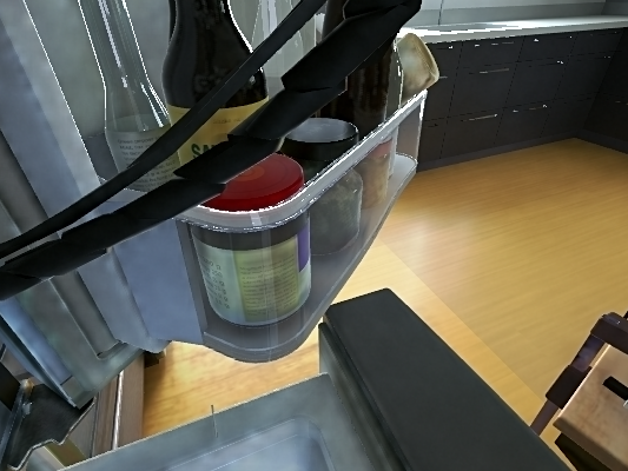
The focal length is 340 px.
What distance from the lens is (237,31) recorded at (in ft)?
0.644

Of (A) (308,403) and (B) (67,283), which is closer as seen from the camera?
(B) (67,283)

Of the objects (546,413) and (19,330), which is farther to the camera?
(546,413)

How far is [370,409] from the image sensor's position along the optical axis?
26.8 centimetres

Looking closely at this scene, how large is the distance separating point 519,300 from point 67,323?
5.374 ft

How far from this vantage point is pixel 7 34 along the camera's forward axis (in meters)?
0.123

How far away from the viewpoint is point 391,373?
28.0 centimetres

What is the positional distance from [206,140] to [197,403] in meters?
1.154

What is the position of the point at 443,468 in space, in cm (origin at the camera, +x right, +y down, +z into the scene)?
(8.6, 15.4, 22.3)

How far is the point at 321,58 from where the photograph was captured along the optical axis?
0.213 ft

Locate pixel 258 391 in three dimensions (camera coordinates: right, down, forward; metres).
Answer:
(-0.188, 0.532, 1.154)

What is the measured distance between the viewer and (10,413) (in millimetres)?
243

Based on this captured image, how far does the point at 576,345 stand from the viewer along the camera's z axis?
1.264 metres

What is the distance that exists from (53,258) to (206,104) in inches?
2.51

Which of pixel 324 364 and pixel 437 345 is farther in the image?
pixel 324 364

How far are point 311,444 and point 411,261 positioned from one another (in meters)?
1.484

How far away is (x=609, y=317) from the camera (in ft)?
1.238
